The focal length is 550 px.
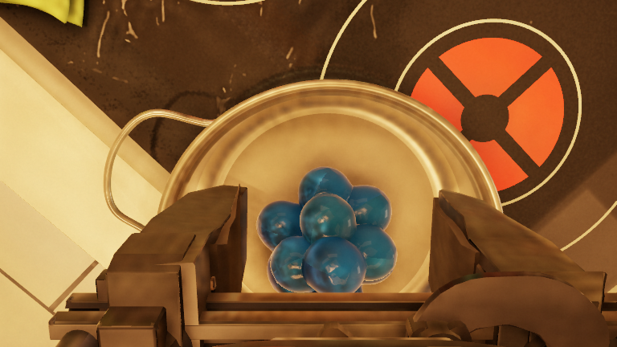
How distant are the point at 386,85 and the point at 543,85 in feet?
0.162

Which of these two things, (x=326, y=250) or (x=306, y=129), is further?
(x=306, y=129)

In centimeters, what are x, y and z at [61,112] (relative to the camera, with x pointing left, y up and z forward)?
(8.0, 2.0, 18.0)

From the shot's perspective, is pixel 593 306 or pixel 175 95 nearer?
pixel 593 306

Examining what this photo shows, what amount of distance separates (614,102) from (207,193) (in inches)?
5.19

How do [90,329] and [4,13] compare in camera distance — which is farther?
[4,13]

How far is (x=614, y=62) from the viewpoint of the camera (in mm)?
172

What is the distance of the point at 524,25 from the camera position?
169 millimetres

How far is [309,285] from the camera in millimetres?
159

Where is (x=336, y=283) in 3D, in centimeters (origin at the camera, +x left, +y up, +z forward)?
(-0.8, -3.0, 15.0)

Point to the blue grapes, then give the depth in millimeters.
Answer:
(342, 257), 150 millimeters

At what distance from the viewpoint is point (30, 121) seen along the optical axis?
18.0 cm

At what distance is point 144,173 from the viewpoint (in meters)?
0.181

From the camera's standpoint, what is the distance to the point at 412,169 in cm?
17.9

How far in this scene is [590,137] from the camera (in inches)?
7.01

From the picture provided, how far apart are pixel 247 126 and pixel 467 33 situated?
7.4 centimetres

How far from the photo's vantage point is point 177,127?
0.177 metres

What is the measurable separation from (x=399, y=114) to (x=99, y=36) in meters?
0.095
